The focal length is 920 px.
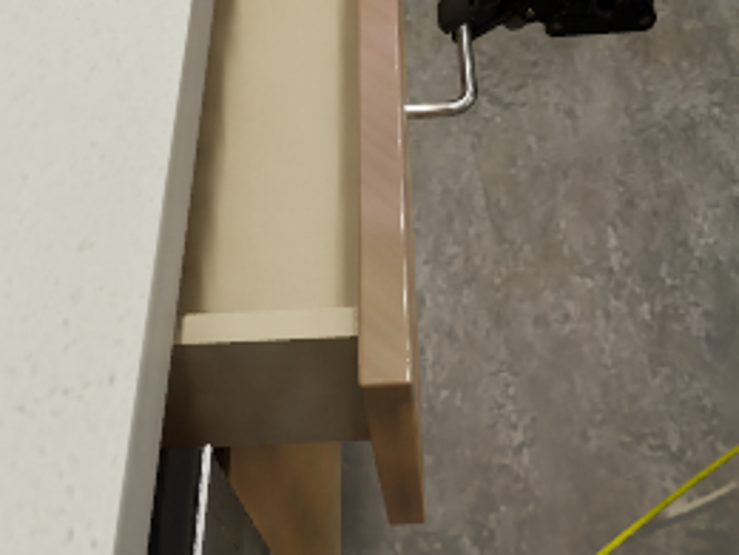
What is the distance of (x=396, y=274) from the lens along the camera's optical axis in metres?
0.325

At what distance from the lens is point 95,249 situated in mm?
296

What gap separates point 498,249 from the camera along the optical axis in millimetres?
1287

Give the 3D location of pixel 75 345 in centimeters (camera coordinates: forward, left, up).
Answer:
(28.0, 8.7, -1.9)

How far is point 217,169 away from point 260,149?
26mm

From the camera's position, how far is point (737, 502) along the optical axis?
1.094 meters

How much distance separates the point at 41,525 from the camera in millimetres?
255

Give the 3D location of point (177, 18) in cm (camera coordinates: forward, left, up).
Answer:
(34.5, 7.3, 10.0)

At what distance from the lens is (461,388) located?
1.191 meters

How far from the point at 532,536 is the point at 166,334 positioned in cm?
87.7

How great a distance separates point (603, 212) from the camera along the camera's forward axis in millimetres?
1304

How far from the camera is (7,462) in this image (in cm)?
26.4

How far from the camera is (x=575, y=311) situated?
1.231 meters

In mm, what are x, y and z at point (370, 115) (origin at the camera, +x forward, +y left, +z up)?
(361, -1, 66)
